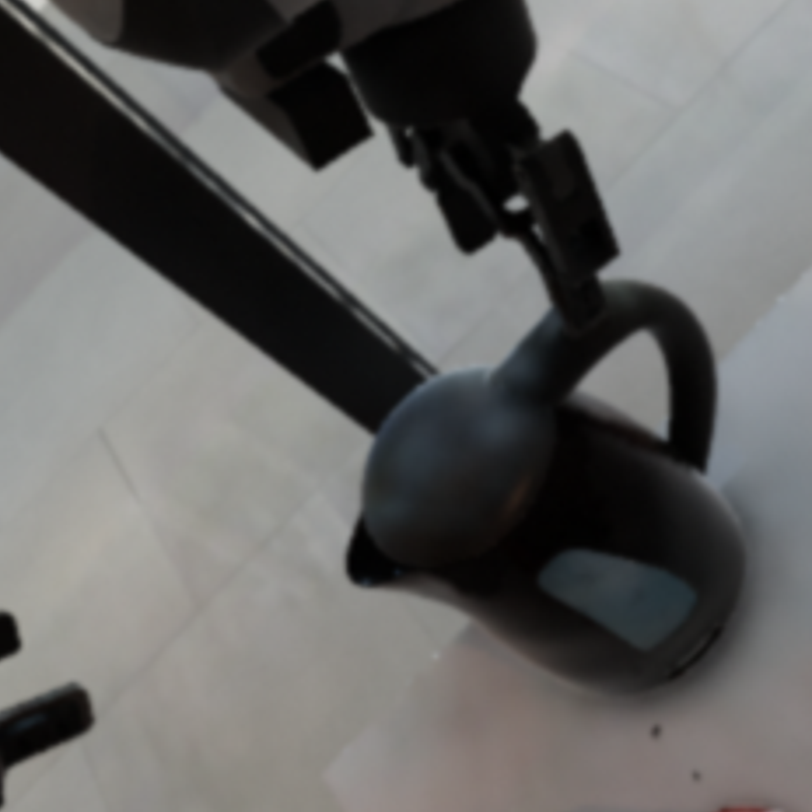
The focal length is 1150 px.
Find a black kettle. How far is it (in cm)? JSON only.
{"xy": [533, 463], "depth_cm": 55.2}
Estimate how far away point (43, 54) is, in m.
0.499
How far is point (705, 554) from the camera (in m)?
0.641
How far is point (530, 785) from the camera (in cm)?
70.3
